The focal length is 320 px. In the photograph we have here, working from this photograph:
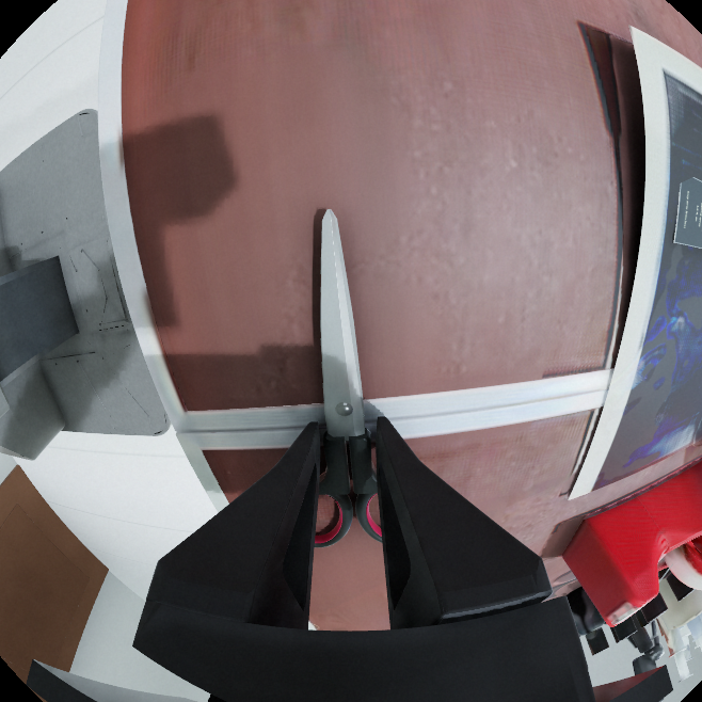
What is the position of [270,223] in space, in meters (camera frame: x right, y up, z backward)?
(-0.023, 0.036, -0.084)

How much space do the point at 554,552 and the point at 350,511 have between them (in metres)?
0.17

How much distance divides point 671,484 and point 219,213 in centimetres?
31.6

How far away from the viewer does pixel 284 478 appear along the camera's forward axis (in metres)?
0.07

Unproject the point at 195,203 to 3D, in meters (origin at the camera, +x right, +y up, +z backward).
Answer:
(-0.045, 0.043, -0.080)

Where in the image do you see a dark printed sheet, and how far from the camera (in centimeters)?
(700, 221), 6.7 centimeters

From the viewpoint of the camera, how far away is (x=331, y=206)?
0.08m

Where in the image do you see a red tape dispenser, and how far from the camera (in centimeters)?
(633, 528), 12.9 centimeters

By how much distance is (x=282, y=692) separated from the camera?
26mm

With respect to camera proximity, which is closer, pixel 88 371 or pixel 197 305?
pixel 197 305

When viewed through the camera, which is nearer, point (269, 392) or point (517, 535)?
point (269, 392)

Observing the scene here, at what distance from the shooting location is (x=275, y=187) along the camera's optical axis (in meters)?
0.08

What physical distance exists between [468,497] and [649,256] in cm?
12.9

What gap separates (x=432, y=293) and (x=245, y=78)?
0.09 metres

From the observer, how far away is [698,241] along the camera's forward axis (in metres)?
0.07

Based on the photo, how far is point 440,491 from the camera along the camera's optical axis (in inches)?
2.42

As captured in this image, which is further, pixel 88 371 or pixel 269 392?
pixel 88 371

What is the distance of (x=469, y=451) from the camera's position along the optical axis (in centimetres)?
12.0

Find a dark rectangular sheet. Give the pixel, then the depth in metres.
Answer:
(654,377), 0.104 metres

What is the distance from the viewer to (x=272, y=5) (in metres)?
0.05
